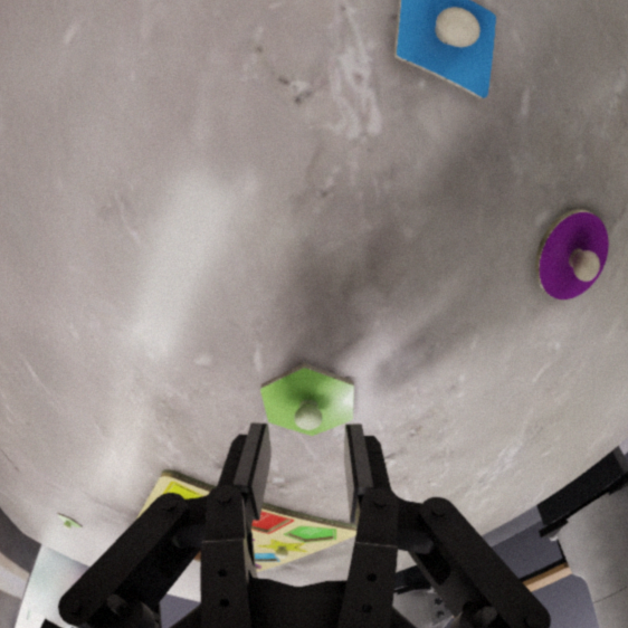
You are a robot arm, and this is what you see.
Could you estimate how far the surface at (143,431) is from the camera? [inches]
about 7.1 in
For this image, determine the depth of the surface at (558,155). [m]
about 0.092 m
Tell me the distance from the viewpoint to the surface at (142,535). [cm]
about 7.6 cm
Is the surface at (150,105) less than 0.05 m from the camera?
no
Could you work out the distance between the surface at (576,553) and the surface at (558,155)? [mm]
about 516 mm
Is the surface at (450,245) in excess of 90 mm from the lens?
yes
